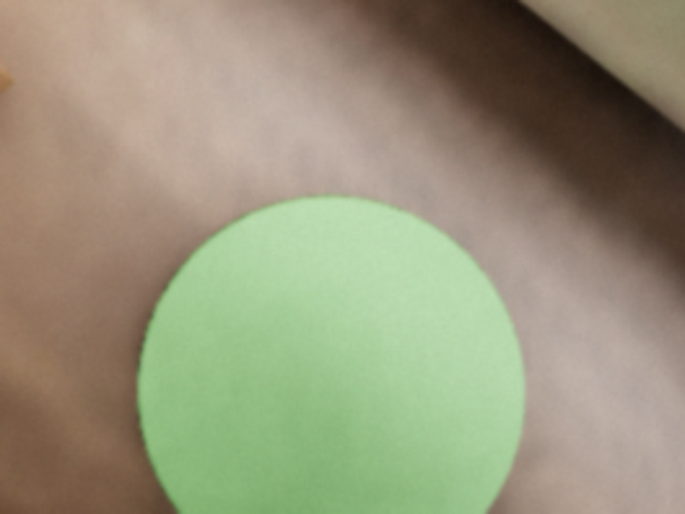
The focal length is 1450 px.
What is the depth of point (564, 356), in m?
0.17
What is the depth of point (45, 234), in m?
0.17
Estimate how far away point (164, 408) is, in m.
0.16
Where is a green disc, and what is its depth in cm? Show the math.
Location: (400, 414)
Opposite edges: (140, 354), (520, 354)
Size in the image = 520 - 140 = 380 px
Actual size ~ 4.3 cm
Distance = focal length * actual size / size in the image = 1450 * 4.3 / 380 = 16.4 cm
